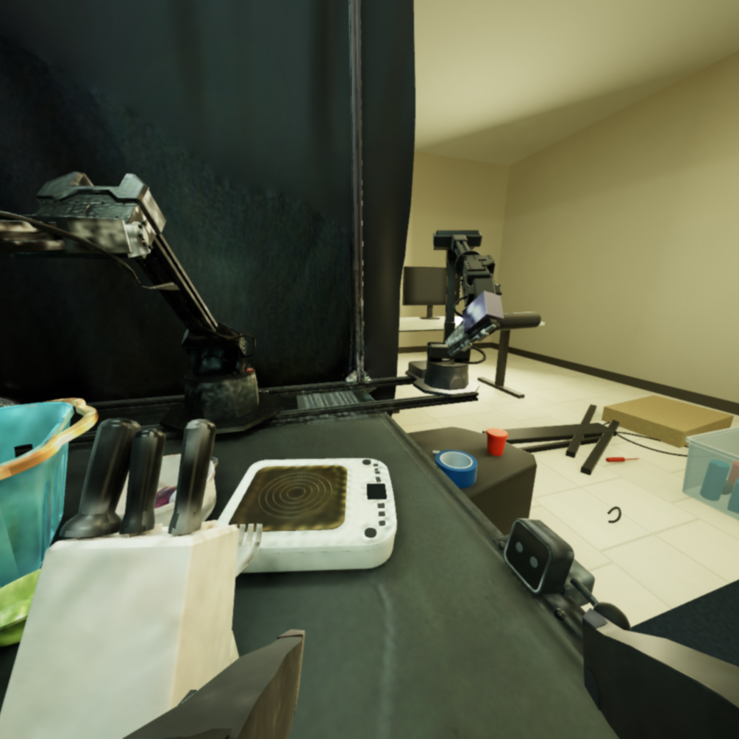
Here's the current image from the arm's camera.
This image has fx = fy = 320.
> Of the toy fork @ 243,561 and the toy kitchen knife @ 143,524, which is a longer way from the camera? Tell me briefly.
Probably the toy fork.
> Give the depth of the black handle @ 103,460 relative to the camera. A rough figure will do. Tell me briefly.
I'd estimate 7 in.
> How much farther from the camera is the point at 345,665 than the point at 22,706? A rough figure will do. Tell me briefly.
Approximately 4 in.
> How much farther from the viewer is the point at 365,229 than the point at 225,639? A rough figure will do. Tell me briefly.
Estimated 23 in.
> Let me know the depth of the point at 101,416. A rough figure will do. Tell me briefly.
The depth is 26 in.
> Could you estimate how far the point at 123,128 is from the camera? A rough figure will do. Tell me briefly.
The depth is 23 in.
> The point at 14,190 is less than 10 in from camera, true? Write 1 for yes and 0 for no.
0
